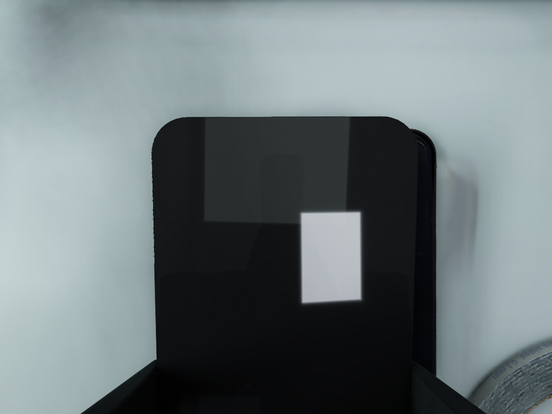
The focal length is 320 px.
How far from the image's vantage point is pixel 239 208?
3.58 inches

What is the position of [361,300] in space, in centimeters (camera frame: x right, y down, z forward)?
(2.4, 2.6, 9.2)

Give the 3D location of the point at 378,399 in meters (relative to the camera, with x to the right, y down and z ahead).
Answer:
(0.030, 0.055, 0.094)

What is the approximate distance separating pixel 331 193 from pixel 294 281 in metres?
0.027

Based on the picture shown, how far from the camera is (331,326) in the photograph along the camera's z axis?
9.3cm

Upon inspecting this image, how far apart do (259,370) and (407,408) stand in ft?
0.144

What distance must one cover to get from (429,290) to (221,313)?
0.077 metres

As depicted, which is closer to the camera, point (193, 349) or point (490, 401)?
point (193, 349)

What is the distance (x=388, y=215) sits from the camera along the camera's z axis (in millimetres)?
90

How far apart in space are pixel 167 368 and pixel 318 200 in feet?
0.215

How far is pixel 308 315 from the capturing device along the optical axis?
0.304ft

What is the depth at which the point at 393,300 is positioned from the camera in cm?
9.2

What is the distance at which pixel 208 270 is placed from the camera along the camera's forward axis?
92mm

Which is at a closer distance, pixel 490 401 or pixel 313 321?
pixel 313 321

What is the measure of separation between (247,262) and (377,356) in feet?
0.151

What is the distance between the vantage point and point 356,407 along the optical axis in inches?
3.72

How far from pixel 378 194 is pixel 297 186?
0.022m

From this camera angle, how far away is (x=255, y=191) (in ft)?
0.297

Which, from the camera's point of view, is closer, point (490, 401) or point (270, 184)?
point (270, 184)

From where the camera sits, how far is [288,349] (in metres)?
0.094

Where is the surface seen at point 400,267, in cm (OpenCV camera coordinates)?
(3.5, 1.7, 9.1)
